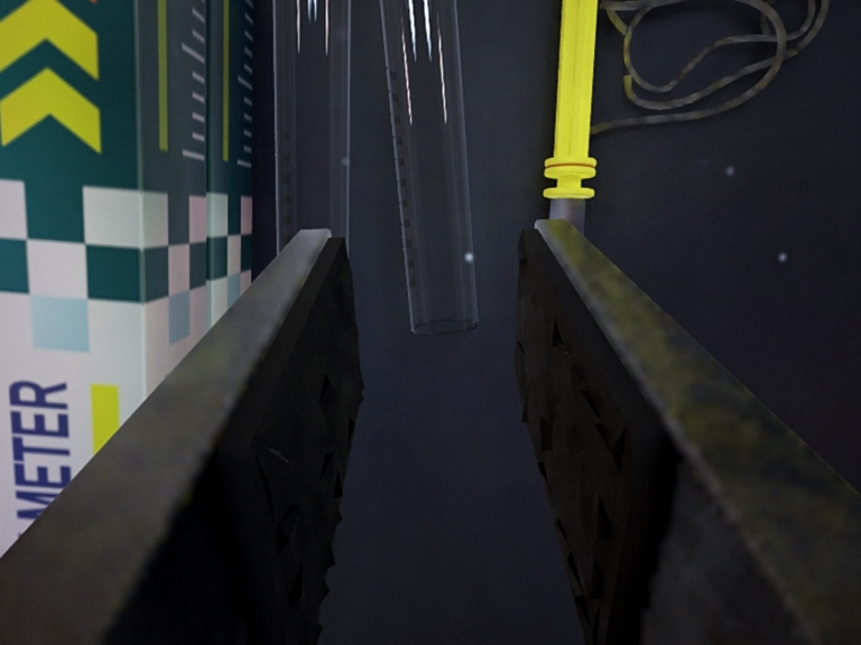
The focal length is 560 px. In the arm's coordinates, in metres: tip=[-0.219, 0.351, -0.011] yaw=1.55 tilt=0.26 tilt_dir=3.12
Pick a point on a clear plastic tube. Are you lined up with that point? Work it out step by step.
Clear plastic tube: pixel (450, 271)
Going straight down, the gripper lands at: (434, 270)
Gap right in the image ≈ 0.004 m
Gap up in the image ≈ -0.001 m
Image right, in the arm's axes = (cos(yaw), sin(yaw)) = (cos(1.55), sin(1.55)) = (0.021, 1.000)
Image up, in the arm's axes = (-sin(yaw), cos(yaw)) = (-1.000, 0.021)
Move = gap right · image right + gap up · image up = 0.004 · (0.021, 1.000) + (-0.001) · (-1.000, 0.021) = (0.001, 0.004) m
Target = tip + move = (-0.219, 0.351) + (0.001, 0.004) = (-0.218, 0.355) m
Distance to move = √(0.001² + 0.004²) = 0.004 m
Lined up (within 0.02 m)? 0.004 < 0.02, so yes
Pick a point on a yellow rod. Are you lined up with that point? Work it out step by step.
Yellow rod: pixel (566, 167)
Going straight down, the gripper lands at: (434, 270)
Gap right in the image ≈ 0.035 m
Gap up in the image ≈ 0.024 m
Image right, in the arm's axes = (cos(yaw), sin(yaw)) = (cos(1.55), sin(1.55)) = (0.021, 1.000)
Image up, in the arm's axes = (-sin(yaw), cos(yaw)) = (-1.000, 0.021)
Move = gap right · image right + gap up · image up = 0.035 · (0.021, 1.000) + 0.024 · (-1.000, 0.021) = (-0.023, 0.036) m
Target = tip + move = (-0.219, 0.351) + (-0.023, 0.036) = (-0.242, 0.387) m
Distance to move = √((-0.023)² + 0.036²) = 0.043 m
Lined up (within 0.02 m)? 0.043 ≥ 0.02, so no
